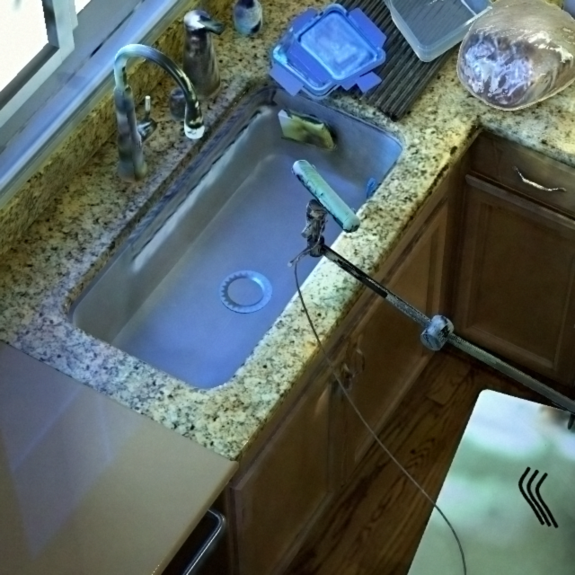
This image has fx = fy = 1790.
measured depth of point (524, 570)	3.2 m
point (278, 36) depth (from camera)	3.9 m
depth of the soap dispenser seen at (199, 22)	3.6 m
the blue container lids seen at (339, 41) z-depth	3.8 m
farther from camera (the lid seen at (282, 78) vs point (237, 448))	the lid seen at (282, 78)
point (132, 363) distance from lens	3.4 m
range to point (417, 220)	3.7 m
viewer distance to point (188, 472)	3.2 m
